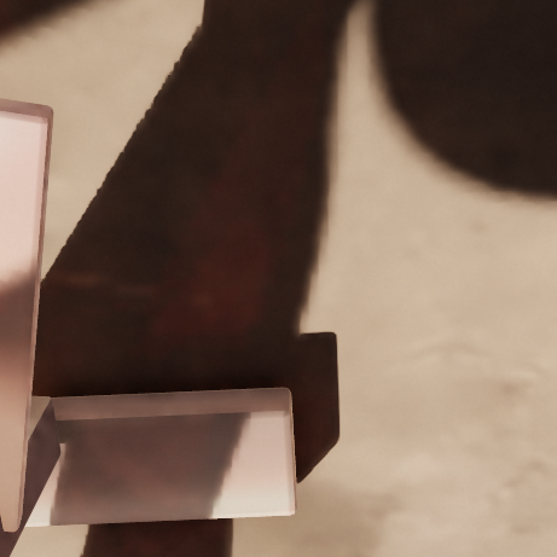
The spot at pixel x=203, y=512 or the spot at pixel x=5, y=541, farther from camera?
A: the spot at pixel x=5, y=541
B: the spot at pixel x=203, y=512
B
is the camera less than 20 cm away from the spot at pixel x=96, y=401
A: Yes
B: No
B
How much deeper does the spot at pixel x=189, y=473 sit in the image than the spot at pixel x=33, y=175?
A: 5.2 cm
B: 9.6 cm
B
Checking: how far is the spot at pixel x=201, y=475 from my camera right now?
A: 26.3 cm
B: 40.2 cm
B
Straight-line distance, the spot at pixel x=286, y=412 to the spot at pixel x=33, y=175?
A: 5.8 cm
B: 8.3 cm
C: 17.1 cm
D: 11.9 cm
D
